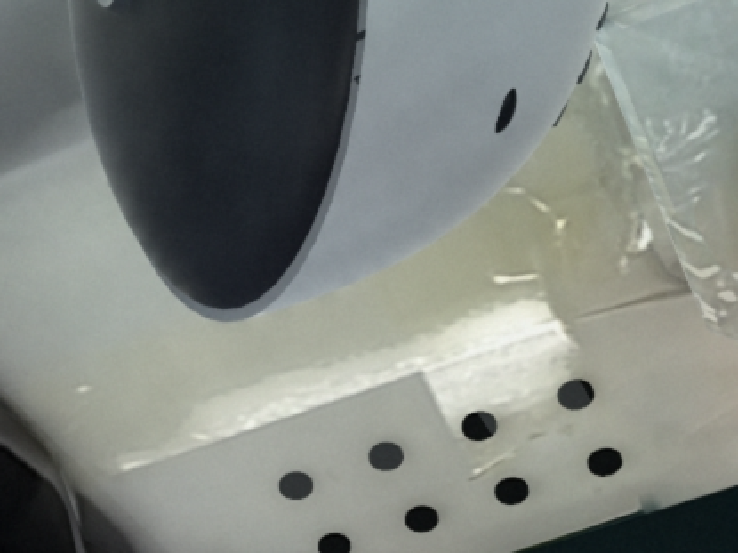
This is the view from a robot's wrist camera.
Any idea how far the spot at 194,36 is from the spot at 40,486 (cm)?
23.3 centimetres
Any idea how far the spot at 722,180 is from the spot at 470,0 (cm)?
16.1 centimetres
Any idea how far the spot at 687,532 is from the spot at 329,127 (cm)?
29.8 centimetres
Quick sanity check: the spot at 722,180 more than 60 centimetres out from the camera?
no
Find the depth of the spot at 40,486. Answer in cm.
37.7 centimetres
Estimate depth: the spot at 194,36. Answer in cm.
17.6 centimetres
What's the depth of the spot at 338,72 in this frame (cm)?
16.0 centimetres
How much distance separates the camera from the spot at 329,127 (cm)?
16.3 centimetres
